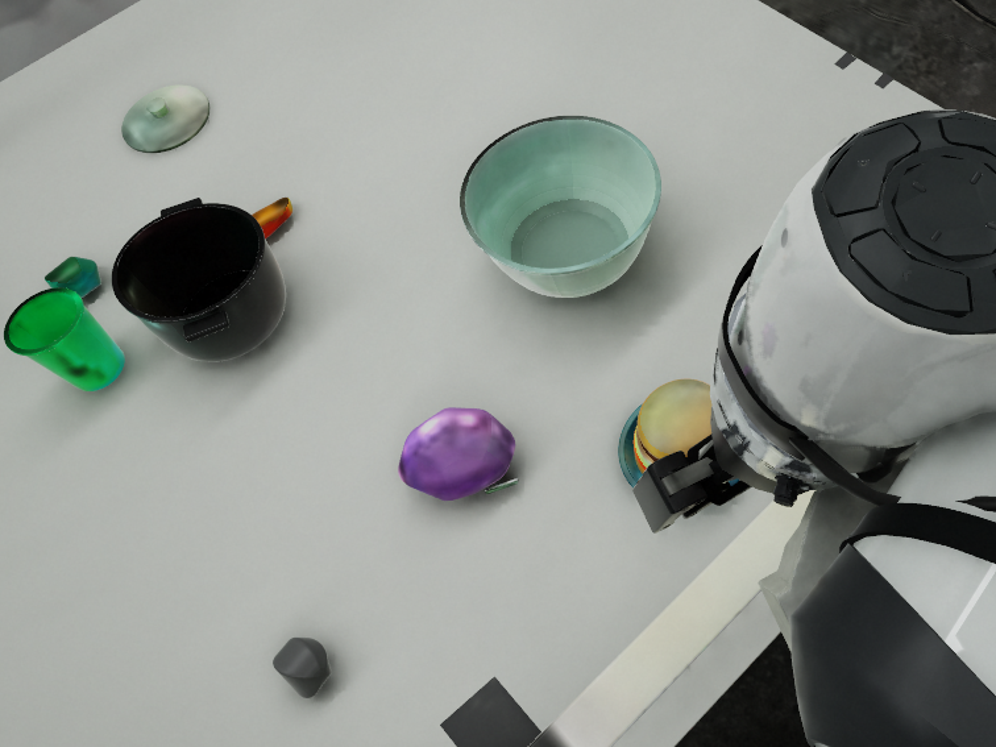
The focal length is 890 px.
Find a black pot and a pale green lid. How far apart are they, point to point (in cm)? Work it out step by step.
Black pot: at (199, 303), depth ≈ 78.9 cm
Pale green lid: at (189, 111), depth ≈ 90.7 cm
Offset in the image plane ≈ 20.9 cm
Depth offset = 90.7 − 78.9 = 11.8 cm
Distance = √(offset in the image plane² + depth offset²) = √(20.9² + 11.8²) = 24.0 cm
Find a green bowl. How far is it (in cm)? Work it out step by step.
Position in the image: (540, 212)
Edge pixels: (501, 135), (631, 265)
Size in pixels = √((631 − 501)² + (265 − 135)²) = 184 px
Physical size ≈ 15.8 cm
Depth = focal length × physical size / size in pixels = 890 × 15.8 / 184 = 76.4 cm
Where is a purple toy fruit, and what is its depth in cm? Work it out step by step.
Position in the image: (449, 465)
Edge pixels: (409, 433), (505, 472)
Size in pixels = √((505 − 409)² + (472 − 433)²) = 104 px
Physical size ≈ 7.6 cm
Depth = focal length × physical size / size in pixels = 890 × 7.6 / 104 = 65.0 cm
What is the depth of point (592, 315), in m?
0.745
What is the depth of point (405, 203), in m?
0.828
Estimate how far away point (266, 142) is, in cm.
88.6
